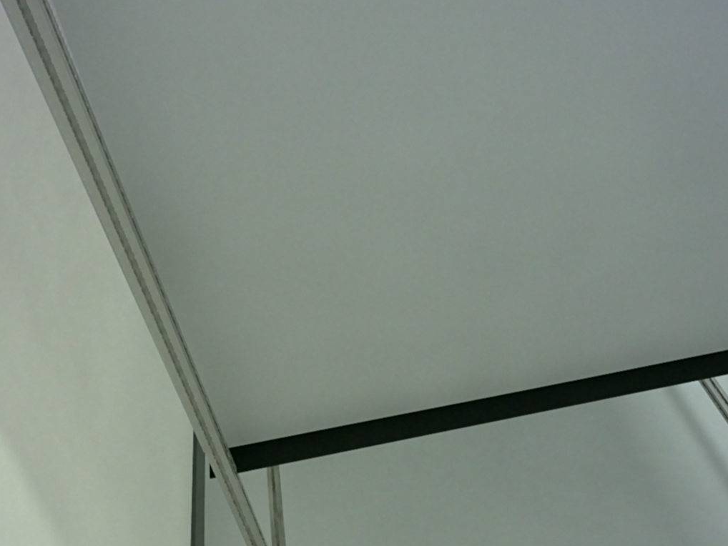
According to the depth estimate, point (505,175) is 94.4 cm from the camera.
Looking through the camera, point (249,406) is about 117.5 cm away.
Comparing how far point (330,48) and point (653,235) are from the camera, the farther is point (653,235).
